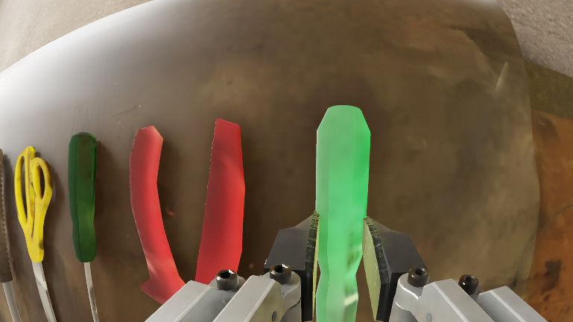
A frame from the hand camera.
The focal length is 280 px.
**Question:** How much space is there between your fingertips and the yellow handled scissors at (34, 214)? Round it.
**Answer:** roughly 11 inches

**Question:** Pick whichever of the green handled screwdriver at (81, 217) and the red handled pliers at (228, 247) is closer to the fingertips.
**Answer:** the red handled pliers

